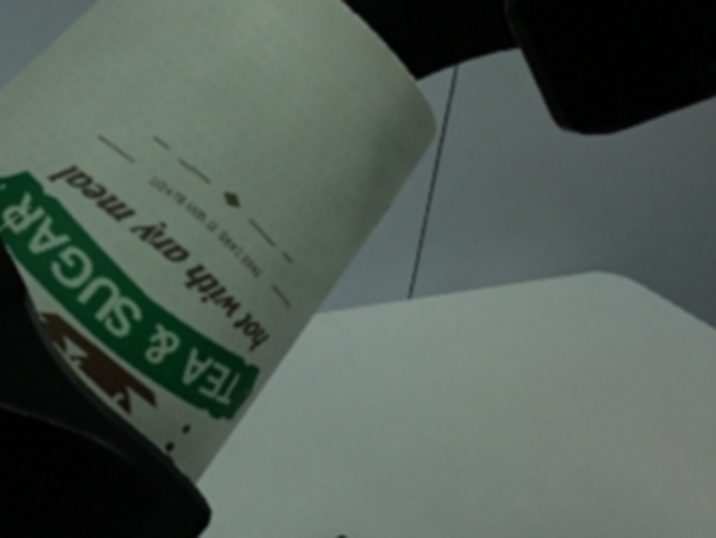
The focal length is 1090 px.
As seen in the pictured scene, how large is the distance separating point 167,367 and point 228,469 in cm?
46.3

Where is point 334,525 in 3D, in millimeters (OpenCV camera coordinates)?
(-13, 134, 581)

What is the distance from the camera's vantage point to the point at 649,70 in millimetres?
148

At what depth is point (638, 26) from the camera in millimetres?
146

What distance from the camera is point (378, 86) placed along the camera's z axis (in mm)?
166

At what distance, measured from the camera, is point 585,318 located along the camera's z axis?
2.798ft

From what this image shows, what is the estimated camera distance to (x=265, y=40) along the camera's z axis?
0.520ft

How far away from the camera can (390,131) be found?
0.559 ft

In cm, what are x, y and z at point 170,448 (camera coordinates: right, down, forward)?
(-2.8, 2.7, 16.2)

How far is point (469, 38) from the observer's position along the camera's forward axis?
0.833 ft

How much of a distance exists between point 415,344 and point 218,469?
213 millimetres

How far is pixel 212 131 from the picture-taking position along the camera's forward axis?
15.5 centimetres

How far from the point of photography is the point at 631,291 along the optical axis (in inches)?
35.90

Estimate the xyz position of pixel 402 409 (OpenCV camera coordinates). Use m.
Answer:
(0.025, 0.087, 0.695)
